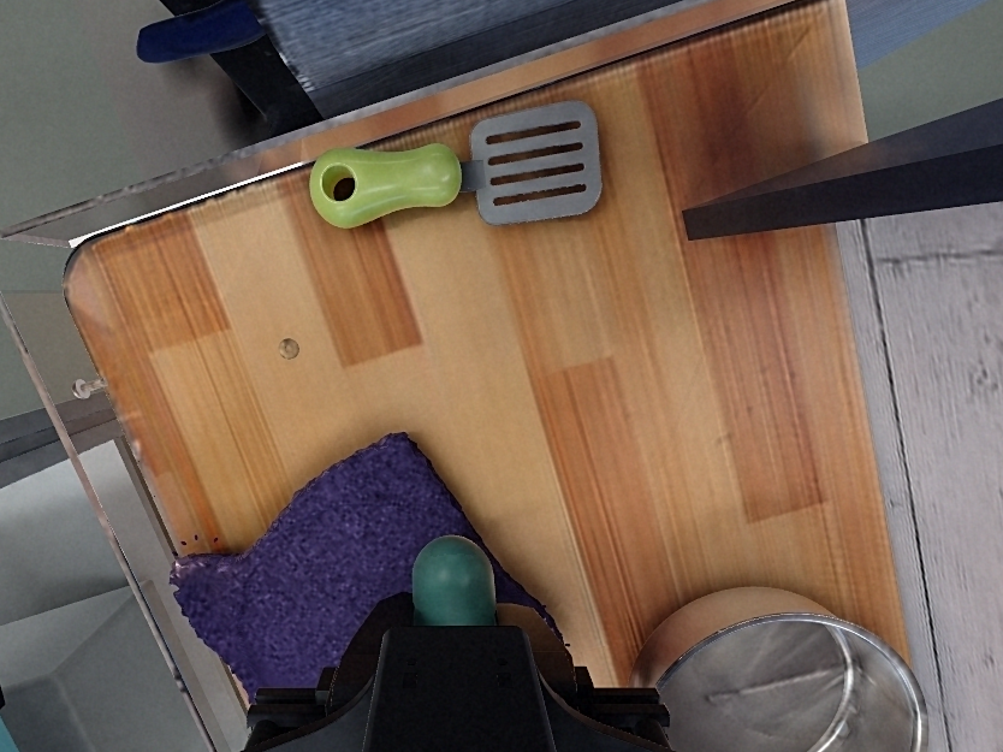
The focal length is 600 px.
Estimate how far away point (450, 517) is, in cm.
20.3
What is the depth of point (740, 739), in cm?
23.2
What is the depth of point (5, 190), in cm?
68.5
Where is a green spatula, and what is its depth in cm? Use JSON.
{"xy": [408, 185], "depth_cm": 17.6}
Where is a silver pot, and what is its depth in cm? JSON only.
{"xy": [796, 729], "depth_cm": 23.1}
